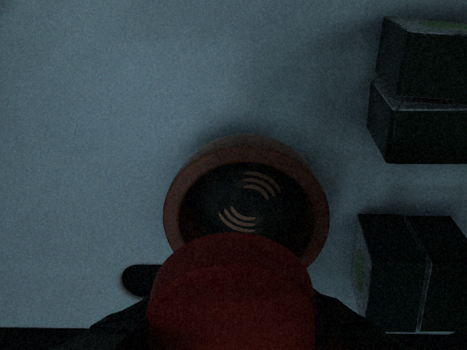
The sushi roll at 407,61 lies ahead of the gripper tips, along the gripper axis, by thirty millimetres.
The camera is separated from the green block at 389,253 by one hundred eighty-six millimetres.
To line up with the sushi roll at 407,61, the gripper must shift right.
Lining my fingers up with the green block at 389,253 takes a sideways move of sixty-two millimetres to the right.
